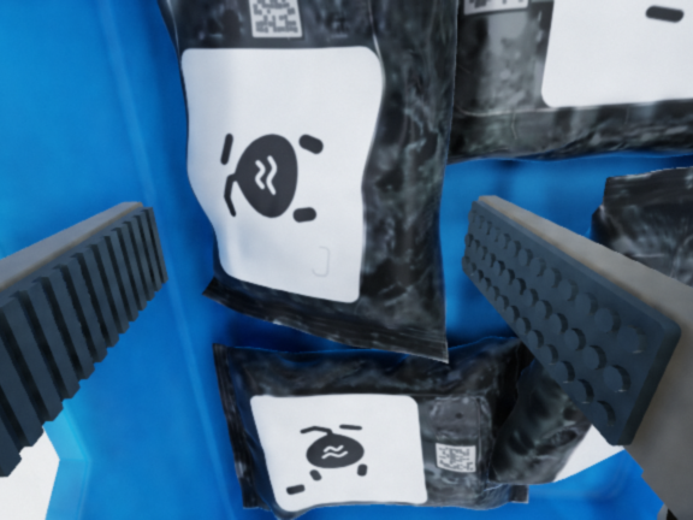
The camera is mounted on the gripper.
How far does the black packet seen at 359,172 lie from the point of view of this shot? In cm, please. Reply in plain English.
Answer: In this image, the depth of the black packet seen at 359,172 is roughly 9 cm.
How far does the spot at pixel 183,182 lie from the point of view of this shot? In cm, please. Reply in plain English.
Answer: In this image, the depth of the spot at pixel 183,182 is roughly 12 cm.
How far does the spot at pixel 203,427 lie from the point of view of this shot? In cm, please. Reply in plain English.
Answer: In this image, the depth of the spot at pixel 203,427 is roughly 15 cm.
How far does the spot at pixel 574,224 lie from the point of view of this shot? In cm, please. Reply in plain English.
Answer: In this image, the depth of the spot at pixel 574,224 is roughly 13 cm.
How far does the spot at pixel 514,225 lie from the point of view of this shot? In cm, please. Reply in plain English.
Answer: In this image, the depth of the spot at pixel 514,225 is roughly 7 cm.
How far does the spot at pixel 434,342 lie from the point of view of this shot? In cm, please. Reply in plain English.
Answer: In this image, the depth of the spot at pixel 434,342 is roughly 10 cm.
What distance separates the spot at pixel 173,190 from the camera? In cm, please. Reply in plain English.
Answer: In this image, the depth of the spot at pixel 173,190 is roughly 12 cm.
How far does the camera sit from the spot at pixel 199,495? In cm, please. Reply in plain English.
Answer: The spot at pixel 199,495 appears at a camera distance of 15 cm.
